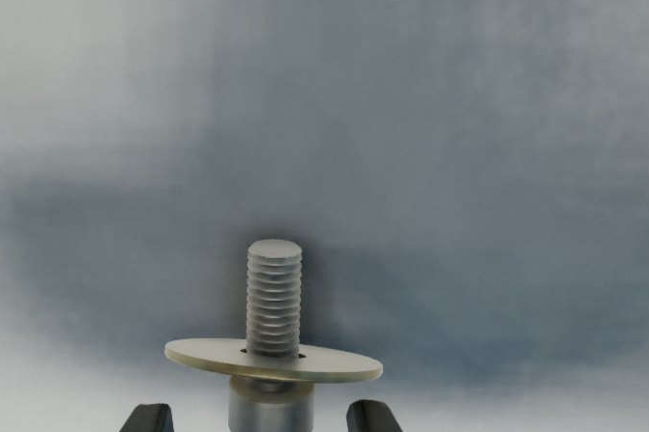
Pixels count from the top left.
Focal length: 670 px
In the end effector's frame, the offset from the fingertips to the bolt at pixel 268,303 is 0.1 cm right, 1.7 cm up and 0.8 cm forward.
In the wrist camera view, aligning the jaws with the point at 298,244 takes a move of 0.5 cm right and 2.0 cm up.
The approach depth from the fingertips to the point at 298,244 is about 1.8 cm.
